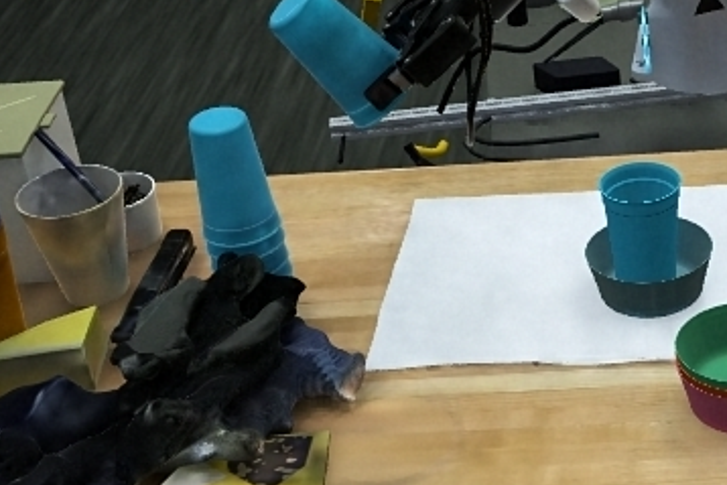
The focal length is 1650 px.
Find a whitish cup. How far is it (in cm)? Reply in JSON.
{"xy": [92, 262], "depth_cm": 159.5}
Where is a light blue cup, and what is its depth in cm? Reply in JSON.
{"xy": [305, 33], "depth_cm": 135.5}
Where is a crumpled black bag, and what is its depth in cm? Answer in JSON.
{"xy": [226, 374], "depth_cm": 142.6}
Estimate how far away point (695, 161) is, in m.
1.779
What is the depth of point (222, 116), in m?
1.506
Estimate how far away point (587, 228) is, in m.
1.679
